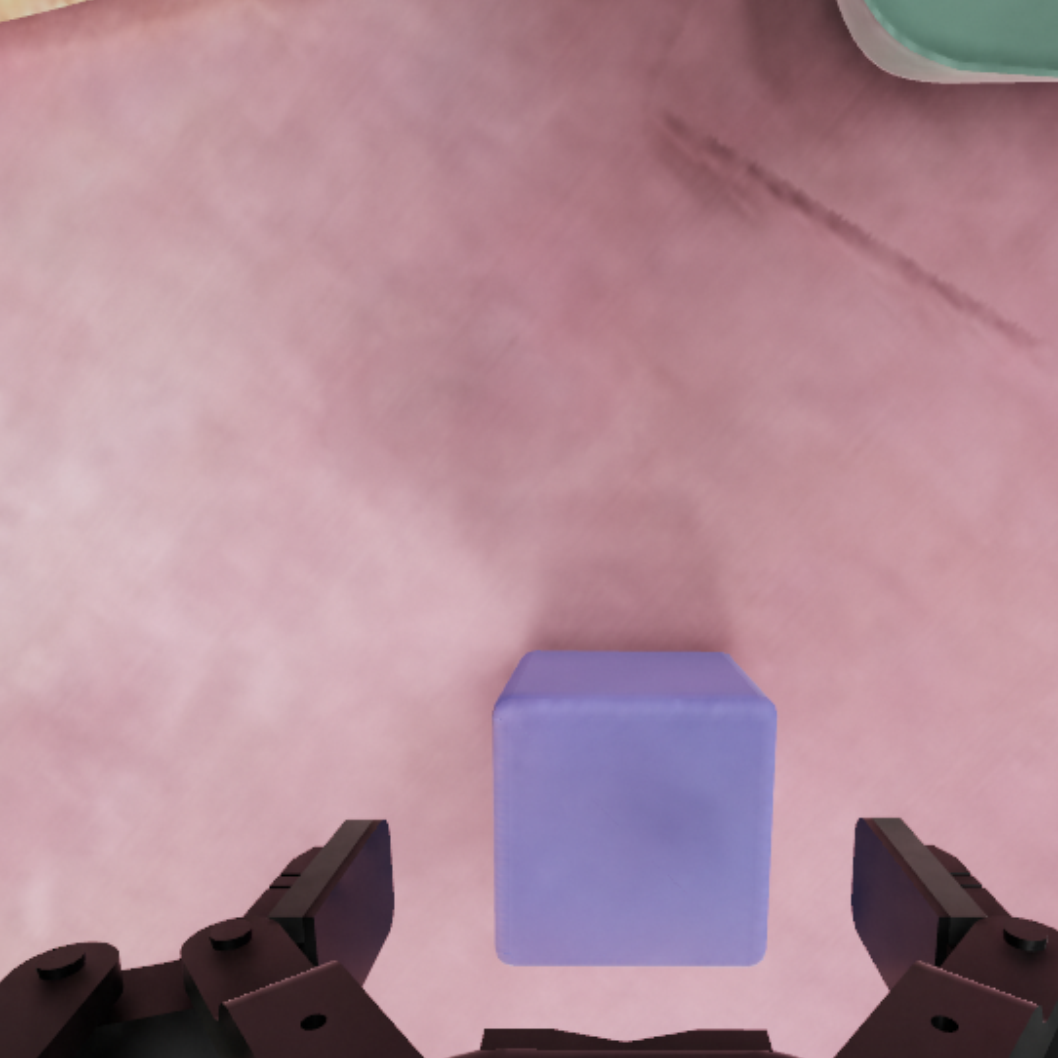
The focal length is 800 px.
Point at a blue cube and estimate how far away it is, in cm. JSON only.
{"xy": [686, 797], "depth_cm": 19.4}
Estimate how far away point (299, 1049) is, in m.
0.075
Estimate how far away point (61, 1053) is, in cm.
8.6
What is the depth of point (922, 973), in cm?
8.6
